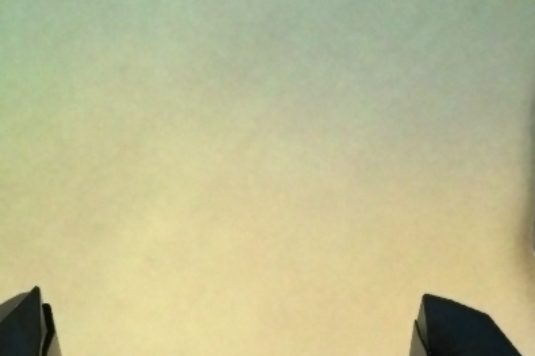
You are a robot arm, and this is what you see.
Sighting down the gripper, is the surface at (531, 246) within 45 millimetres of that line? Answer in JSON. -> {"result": false}
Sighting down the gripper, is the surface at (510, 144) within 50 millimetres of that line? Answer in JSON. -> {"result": false}
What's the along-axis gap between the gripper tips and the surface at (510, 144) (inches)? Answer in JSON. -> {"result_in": 4.5}
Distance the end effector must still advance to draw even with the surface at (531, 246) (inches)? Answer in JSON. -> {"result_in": 4.4}
